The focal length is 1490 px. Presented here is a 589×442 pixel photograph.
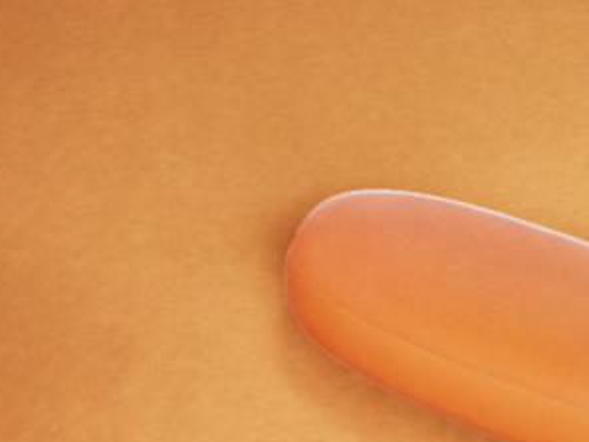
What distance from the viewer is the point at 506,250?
0.867 ft

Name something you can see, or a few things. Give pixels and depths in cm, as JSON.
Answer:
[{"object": "orange-red capsule", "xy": [449, 290], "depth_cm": 25.8}]

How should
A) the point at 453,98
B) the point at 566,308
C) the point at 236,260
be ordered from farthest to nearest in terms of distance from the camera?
the point at 453,98, the point at 236,260, the point at 566,308

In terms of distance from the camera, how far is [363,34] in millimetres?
343

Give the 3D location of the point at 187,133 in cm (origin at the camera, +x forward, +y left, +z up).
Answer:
(32.0, 2.3, 1.9)

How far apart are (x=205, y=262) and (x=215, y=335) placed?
0.02 metres

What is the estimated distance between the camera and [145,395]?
10.59 inches

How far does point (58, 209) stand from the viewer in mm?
303

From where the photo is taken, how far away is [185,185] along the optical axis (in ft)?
1.01

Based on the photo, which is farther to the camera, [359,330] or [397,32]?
[397,32]

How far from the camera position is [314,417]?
0.27 metres

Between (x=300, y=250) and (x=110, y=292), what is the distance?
0.135 feet

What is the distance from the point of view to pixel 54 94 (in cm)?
33.0

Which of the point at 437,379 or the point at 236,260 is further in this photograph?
the point at 236,260

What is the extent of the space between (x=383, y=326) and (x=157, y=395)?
4.4 centimetres

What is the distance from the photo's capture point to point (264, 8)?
35.1 cm

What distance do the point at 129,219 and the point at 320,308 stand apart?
0.05 meters

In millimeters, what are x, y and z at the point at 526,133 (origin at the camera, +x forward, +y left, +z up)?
(318, -49, 18)
